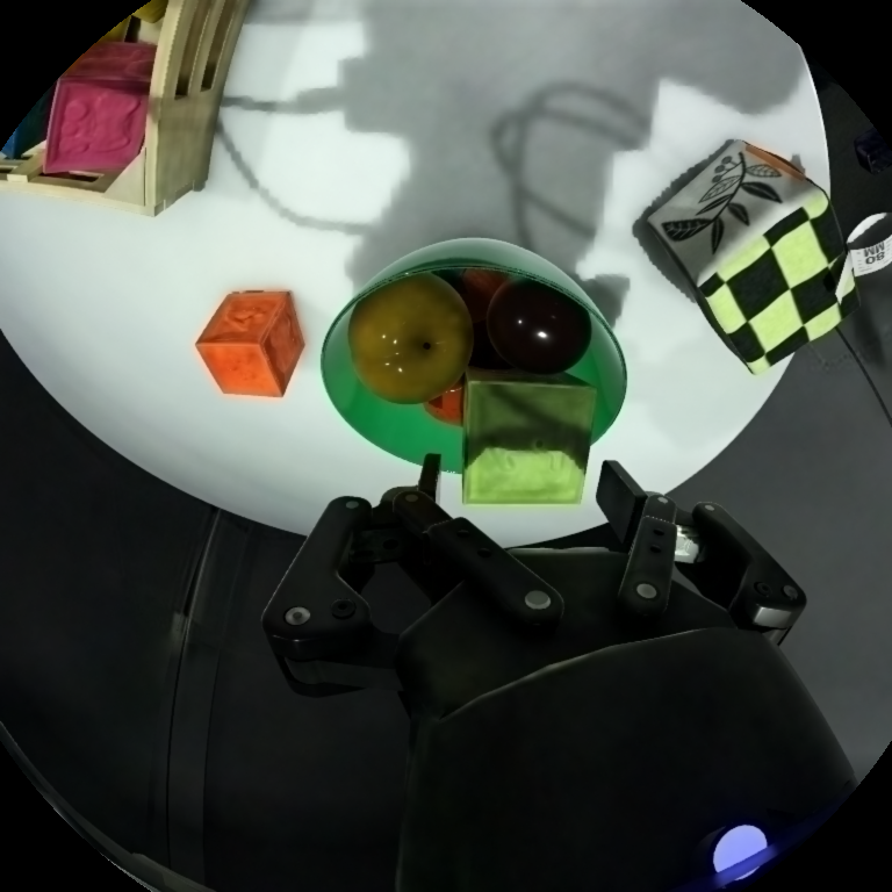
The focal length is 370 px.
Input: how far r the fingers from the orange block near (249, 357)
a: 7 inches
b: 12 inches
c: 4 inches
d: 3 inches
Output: a: 7 inches
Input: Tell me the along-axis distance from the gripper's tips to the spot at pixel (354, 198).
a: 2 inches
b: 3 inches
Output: a: 2 inches
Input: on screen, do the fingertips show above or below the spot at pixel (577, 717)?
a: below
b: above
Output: b: above
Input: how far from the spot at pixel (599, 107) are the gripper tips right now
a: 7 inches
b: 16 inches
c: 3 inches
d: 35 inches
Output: a: 7 inches
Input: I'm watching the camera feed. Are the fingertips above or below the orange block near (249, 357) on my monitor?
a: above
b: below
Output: b: below
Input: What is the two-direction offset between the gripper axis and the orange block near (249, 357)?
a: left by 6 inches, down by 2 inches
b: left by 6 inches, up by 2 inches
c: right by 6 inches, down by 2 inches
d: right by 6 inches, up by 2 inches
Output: b: left by 6 inches, up by 2 inches
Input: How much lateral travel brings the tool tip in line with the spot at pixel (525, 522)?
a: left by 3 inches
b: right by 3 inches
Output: b: right by 3 inches
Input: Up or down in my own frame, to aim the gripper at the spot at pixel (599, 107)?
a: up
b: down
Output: a: up
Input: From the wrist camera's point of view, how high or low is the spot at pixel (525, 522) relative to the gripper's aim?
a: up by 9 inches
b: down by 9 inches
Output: b: down by 9 inches
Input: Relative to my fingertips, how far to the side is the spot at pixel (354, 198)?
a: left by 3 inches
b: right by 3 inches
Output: a: left by 3 inches
